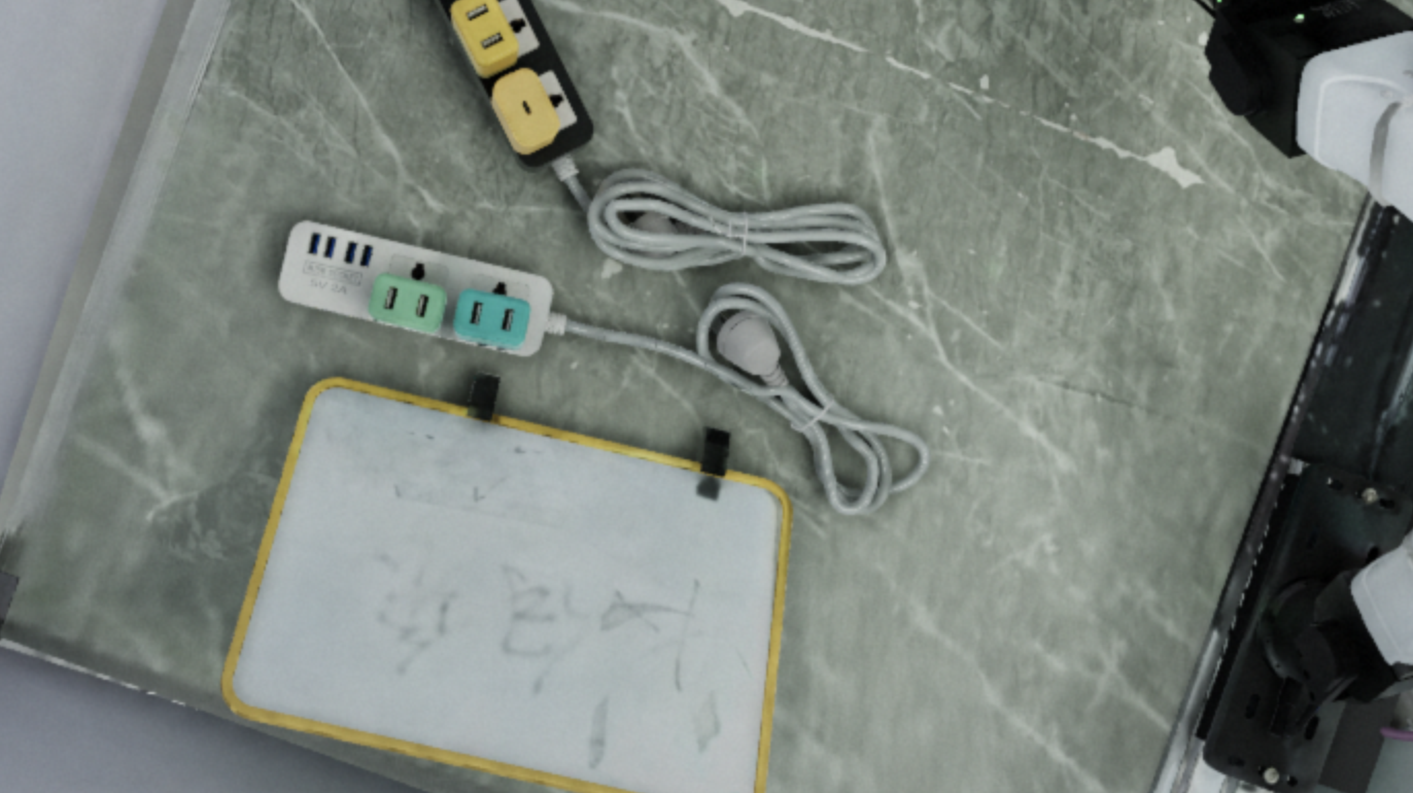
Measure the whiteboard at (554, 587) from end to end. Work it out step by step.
Real size ~ 29.7 cm
Edge pixels: (266, 523), (780, 638)
Size in pixels = sqrt((780 - 266)**2 + (638 - 523)**2) = 527 px
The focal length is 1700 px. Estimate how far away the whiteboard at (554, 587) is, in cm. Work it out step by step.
Distance from the camera = focal length * real size / size in pixels = 1700 * 29.7 / 527 = 95.8 cm
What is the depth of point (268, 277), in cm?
102.3
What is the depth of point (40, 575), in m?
1.01
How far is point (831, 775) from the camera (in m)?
1.05
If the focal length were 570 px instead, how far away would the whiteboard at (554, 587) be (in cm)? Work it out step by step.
Distance from the camera = focal length * real size / size in pixels = 570 * 29.7 / 527 = 32.1 cm
